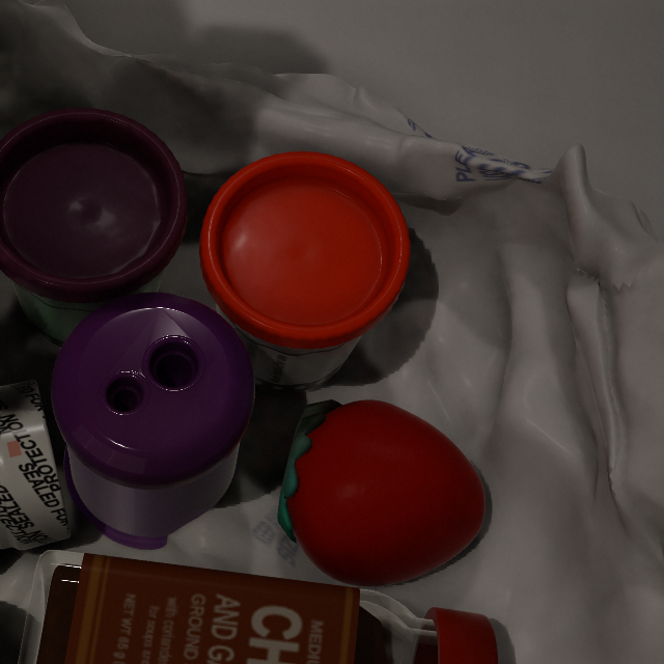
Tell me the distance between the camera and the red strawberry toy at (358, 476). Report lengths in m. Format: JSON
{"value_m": 0.348}

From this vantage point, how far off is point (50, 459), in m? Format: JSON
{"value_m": 0.342}

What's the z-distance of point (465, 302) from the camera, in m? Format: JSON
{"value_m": 0.402}

